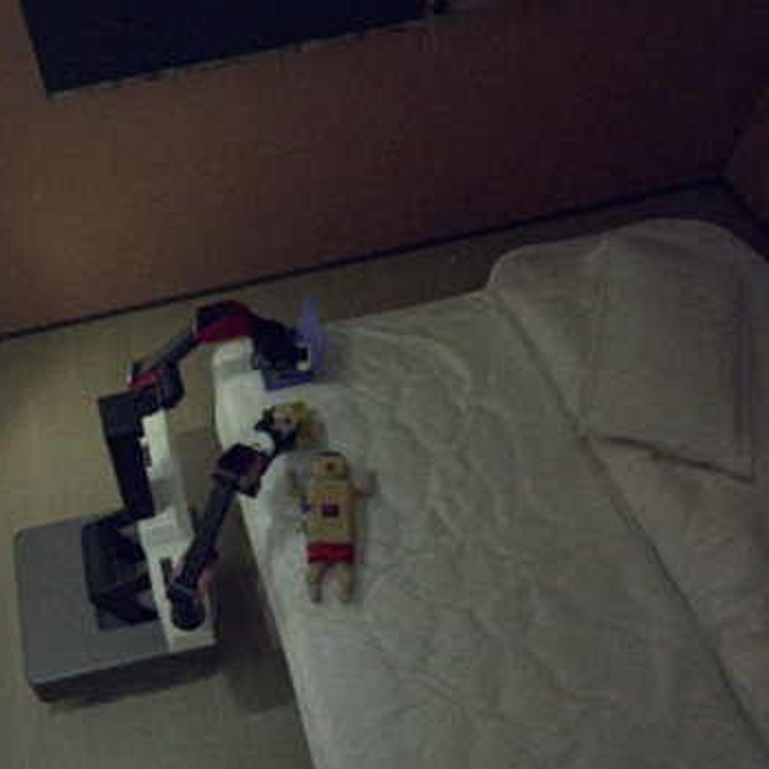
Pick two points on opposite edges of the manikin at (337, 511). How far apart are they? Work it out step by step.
Real size ≈ 39.4 cm
Endpoints: (326, 451), (352, 591)
Apparent size = √((352 - 326)² + (591 - 451)²) = 142 px
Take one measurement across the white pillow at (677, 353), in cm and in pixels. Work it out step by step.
Real size ≈ 42.7 cm
Endpoints: (595, 342), (751, 363)
Apparent size = √((751 - 595)² + (363 - 342)²) = 157 px
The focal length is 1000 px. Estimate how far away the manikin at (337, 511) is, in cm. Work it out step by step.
Distance from the camera = focal length · real size / apparent size = 1000 · 39.4 / 142 = 277.5 cm
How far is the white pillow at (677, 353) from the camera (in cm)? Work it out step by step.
Distance from the camera = focal length · real size / apparent size = 1000 · 42.7 / 157 = 272.0 cm
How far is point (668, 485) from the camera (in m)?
2.654
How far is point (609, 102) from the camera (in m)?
3.723
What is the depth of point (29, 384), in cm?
378.6
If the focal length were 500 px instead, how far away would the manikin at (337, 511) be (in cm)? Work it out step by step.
Distance from the camera = focal length · real size / apparent size = 500 · 39.4 / 142 = 138.7 cm
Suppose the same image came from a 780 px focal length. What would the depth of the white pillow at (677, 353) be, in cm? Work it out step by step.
Distance from the camera = focal length · real size / apparent size = 780 · 42.7 / 157 = 212.1 cm
